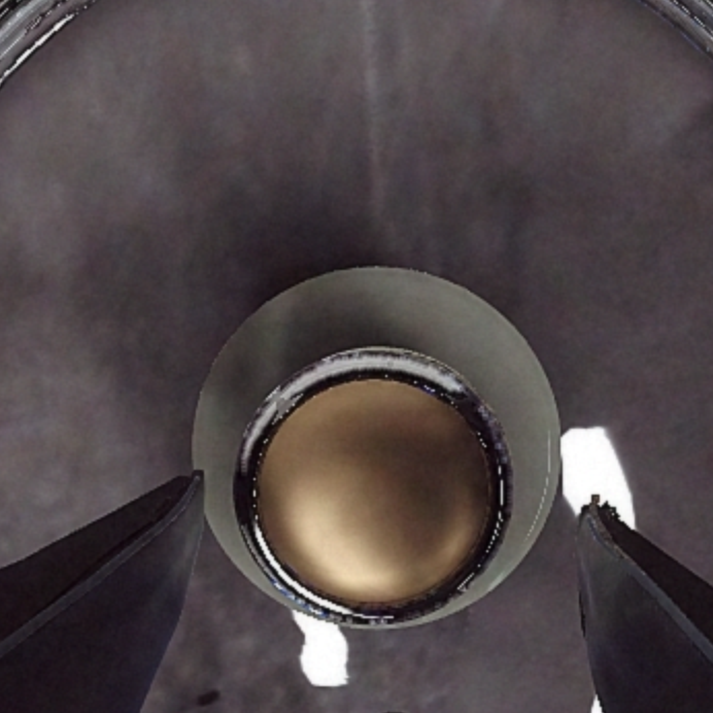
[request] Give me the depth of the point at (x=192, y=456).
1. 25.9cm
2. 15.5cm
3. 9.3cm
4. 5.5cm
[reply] 2
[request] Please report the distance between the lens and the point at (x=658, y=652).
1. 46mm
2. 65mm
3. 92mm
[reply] 3
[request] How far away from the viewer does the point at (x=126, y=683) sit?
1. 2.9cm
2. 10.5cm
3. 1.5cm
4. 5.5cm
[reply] 2
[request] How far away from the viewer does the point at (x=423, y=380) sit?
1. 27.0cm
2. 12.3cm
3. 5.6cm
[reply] 2
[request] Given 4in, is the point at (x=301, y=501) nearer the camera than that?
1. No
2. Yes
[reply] 1
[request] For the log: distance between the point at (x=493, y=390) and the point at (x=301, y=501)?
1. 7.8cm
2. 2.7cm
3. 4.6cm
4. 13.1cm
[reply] 3
